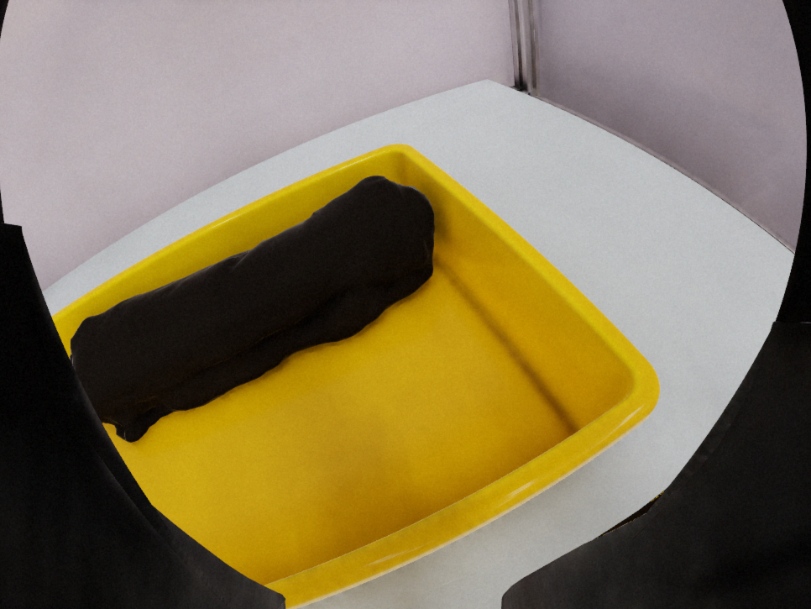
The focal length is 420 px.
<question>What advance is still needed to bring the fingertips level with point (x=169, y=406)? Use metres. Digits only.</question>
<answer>0.170</answer>
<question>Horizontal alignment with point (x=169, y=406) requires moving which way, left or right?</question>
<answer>left</answer>
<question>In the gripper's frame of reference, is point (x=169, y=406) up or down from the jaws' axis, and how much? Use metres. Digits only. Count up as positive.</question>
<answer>0.011</answer>
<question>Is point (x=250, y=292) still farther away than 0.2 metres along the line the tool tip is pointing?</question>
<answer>no</answer>
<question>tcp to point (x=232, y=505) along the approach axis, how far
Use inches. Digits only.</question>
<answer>5.3</answer>
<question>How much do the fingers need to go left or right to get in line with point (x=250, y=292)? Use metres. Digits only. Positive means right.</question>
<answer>-0.080</answer>
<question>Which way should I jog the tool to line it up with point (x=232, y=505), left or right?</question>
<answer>left</answer>
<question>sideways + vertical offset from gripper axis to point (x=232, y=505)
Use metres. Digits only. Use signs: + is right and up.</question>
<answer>[-0.086, -0.038]</answer>
